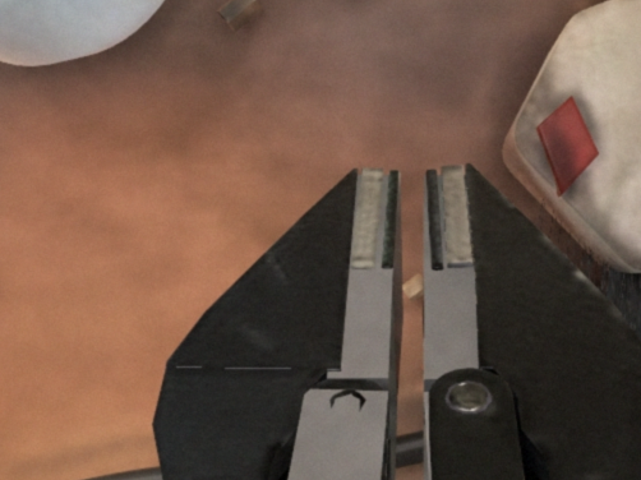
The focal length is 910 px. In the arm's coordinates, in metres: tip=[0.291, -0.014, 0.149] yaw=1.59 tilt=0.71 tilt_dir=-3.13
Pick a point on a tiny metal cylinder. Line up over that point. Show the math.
Tiny metal cylinder: pixel (236, 8)
Spot straight below the gripper: (412, 271)
Error right in the picture ≈ -0.036 m
Error up in the picture ≈ 0.054 m
Picture right, in the arm's axes = (cos(yaw), sin(yaw)) = (cos(1.59), sin(1.59)) = (-0.019, 1.000)
Picture up, in the arm's axes = (-sin(yaw), cos(yaw)) = (-1.000, -0.019)
Move = error right · picture right + error up · picture up = -0.036 · (-0.019, 1.000) + 0.054 · (-1.000, -0.019) = (-0.053, -0.037) m
Goal = tip + move = (0.291, -0.014) + (-0.053, -0.037) = (0.238, -0.051) m
Distance to move = √((-0.053)² + (-0.037)²) = 0.065 m
Lined up already (within 0.02 m)? 0.065 ≥ 0.02, so no
